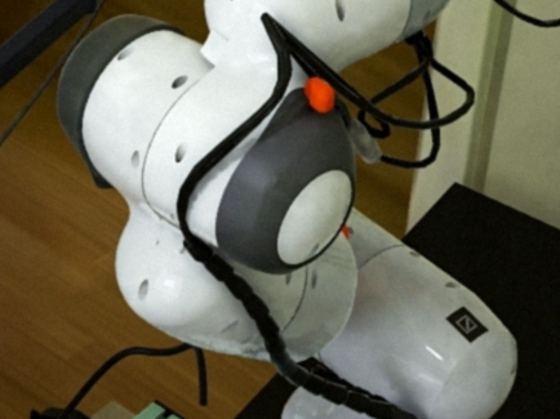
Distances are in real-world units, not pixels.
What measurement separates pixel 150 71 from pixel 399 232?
2.107m

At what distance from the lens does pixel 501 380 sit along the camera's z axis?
6.152 feet

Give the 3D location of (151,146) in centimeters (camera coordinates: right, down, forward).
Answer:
(-8.1, -4.0, 162.3)

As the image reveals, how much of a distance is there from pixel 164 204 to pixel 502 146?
1.571m

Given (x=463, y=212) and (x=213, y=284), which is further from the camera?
(x=463, y=212)

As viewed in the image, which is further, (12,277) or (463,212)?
(12,277)

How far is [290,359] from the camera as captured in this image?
177.2 cm

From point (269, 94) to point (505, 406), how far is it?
4.230 ft

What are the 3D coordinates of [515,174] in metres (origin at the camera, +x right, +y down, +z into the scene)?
(0.291, -0.043, 3.173)

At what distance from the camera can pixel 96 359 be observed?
11.398 ft

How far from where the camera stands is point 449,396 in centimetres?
185.8

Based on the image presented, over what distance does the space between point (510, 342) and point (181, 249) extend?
32.1cm

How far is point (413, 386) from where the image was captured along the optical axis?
1865 mm

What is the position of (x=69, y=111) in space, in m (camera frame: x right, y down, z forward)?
(-0.138, -0.064, 1.670)

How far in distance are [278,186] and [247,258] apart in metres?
0.056

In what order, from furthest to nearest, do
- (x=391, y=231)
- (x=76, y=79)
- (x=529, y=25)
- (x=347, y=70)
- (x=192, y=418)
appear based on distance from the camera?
(x=347, y=70)
(x=391, y=231)
(x=192, y=418)
(x=529, y=25)
(x=76, y=79)

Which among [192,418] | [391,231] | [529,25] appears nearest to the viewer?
[529,25]

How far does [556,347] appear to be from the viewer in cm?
292.0

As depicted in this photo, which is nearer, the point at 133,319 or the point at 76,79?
the point at 76,79

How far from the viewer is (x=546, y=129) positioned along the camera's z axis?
10.177 feet

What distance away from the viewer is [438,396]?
1.858 meters

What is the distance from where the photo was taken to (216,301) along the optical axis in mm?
1689

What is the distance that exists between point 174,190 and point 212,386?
1.853 meters
